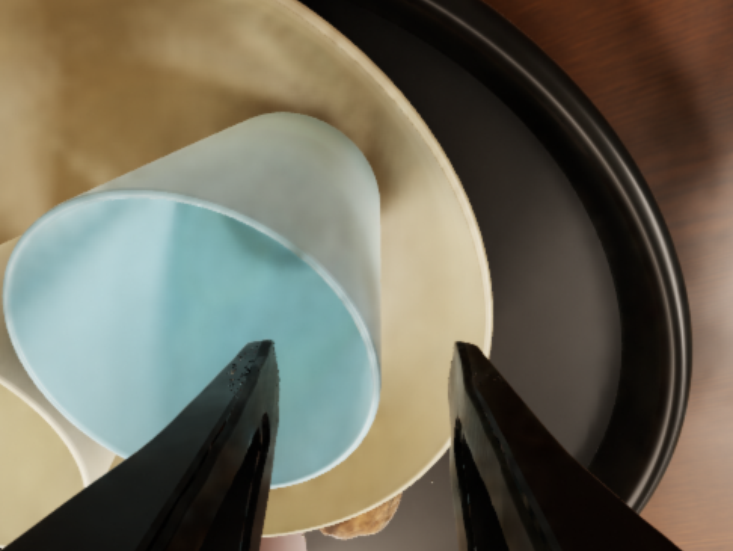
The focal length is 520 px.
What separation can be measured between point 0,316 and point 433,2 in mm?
129

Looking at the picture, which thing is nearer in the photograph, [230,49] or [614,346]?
[230,49]

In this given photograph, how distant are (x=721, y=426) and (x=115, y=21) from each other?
0.882 ft

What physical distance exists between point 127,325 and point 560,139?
13.0cm

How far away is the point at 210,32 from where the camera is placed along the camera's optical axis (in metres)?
0.15

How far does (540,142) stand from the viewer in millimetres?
165

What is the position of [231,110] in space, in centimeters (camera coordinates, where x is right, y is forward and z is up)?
(-4.3, 16.2, 5.3)

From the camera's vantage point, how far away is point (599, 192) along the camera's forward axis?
6.11 inches

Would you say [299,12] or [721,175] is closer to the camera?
[299,12]

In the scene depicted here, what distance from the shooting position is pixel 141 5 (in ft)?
0.46

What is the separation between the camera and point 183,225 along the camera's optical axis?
0.518 ft

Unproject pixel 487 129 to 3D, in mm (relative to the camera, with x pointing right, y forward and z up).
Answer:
(38, 160, 46)

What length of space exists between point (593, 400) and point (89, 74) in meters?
0.22

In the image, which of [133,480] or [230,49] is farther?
[230,49]

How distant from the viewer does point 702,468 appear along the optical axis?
23.4 centimetres

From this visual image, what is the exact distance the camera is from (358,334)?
0.447 feet

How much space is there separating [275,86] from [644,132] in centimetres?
11.6

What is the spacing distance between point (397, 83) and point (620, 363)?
0.14m

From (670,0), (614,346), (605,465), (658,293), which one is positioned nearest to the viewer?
(670,0)

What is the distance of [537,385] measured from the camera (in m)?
0.21

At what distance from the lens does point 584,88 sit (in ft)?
0.51

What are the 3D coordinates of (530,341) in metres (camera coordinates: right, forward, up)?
(0.063, 0.202, -0.025)

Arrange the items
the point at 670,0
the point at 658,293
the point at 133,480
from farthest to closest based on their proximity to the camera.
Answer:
the point at 658,293 > the point at 670,0 > the point at 133,480
